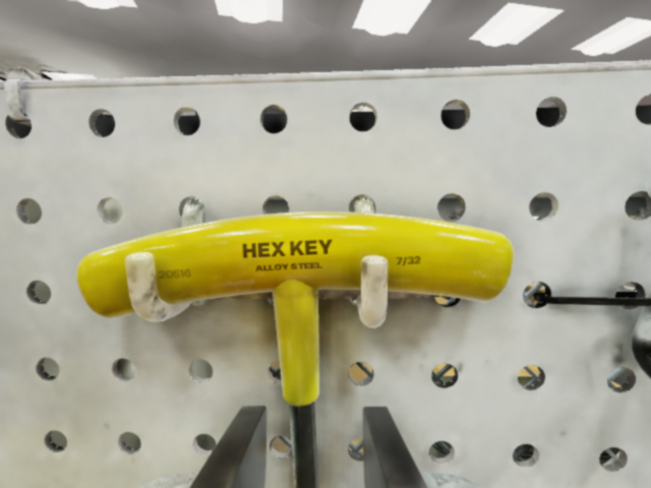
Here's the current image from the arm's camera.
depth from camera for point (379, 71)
3.1 inches

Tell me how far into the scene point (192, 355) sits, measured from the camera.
3.6 inches

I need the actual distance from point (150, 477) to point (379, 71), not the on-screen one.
5.7 inches

